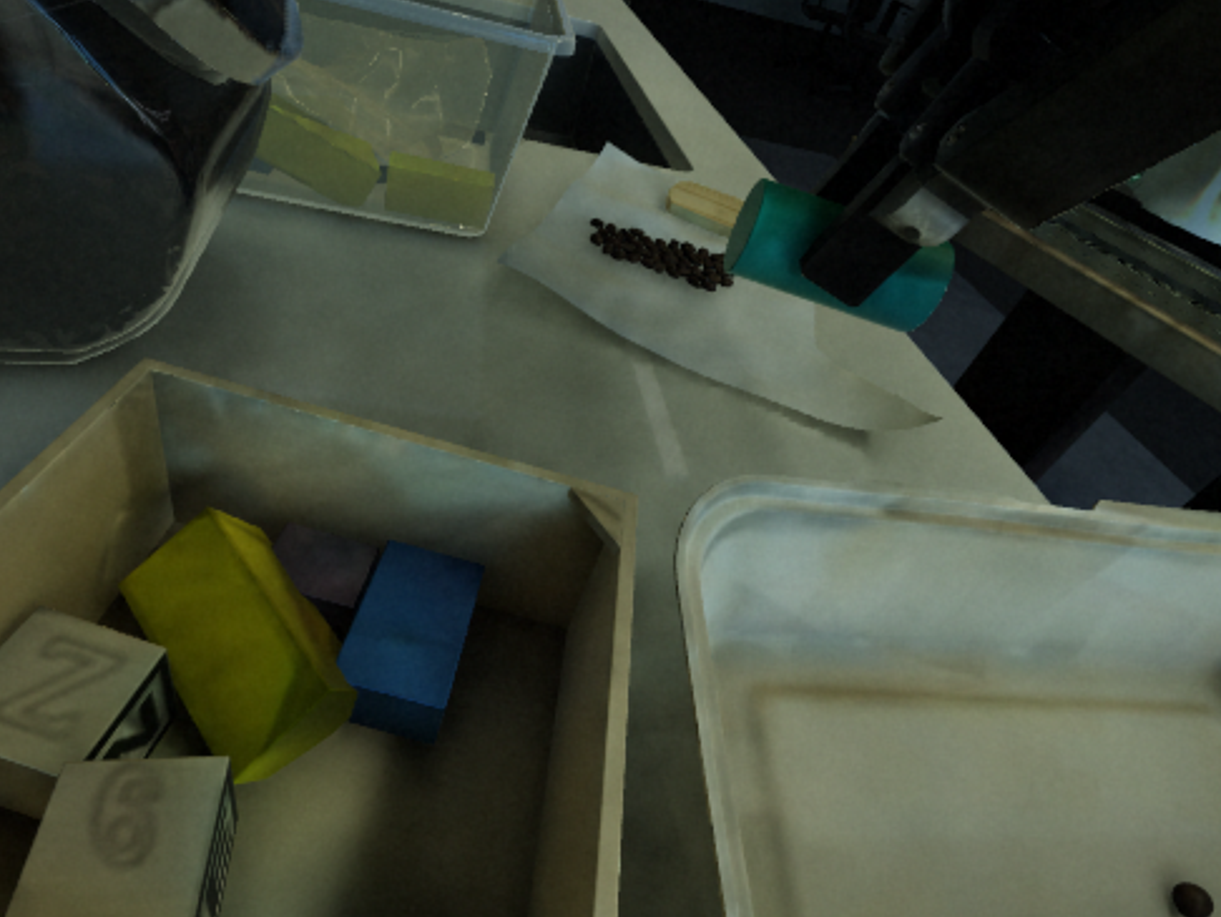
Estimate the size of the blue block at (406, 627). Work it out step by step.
Real span ≈ 4.8 cm
Endpoints: (378, 730), (428, 550)
Span in pixels = √((428 - 378)² + (730 - 550)²) = 187 px
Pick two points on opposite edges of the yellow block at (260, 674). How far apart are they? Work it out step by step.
Real span ≈ 6.2 cm
Endpoints: (170, 539), (310, 748)
Span in pixels = √((310 - 170)² + (748 - 539)²) = 252 px
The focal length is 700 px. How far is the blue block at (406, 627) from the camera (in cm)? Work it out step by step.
Depth = focal length × real span / span in pixels = 700 × 4.8 / 187 = 18.0 cm
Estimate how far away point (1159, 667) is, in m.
0.228
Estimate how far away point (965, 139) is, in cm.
14.8
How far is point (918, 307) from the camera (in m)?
0.204
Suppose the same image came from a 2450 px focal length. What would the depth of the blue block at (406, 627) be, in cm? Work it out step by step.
Depth = focal length × real span / span in pixels = 2450 × 4.8 / 187 = 62.9 cm
